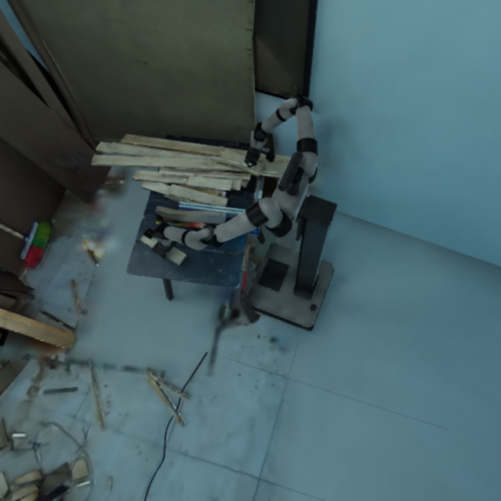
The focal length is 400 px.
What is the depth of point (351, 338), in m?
2.702
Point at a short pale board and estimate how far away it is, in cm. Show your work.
Pixel: (198, 181)
Endpoints: (188, 180), (231, 185)
Size in the image = sqrt((231 - 188)**2 + (185 - 180)**2) = 43 px
Actual size ~ 23.9 cm
Distance = focal length * actual size / size in the image = 400 * 23.9 / 43 = 222.3 cm
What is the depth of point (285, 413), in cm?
249.5
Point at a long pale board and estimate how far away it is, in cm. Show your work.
Pixel: (100, 160)
Endpoints: (92, 159), (224, 165)
Size in the image = sqrt((224 - 92)**2 + (165 - 159)**2) = 132 px
Actual size ~ 73.4 cm
Distance = focal length * actual size / size in the image = 400 * 73.4 / 132 = 222.4 cm
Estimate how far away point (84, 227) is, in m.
2.945
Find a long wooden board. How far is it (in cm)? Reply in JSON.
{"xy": [192, 147], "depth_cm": 230.3}
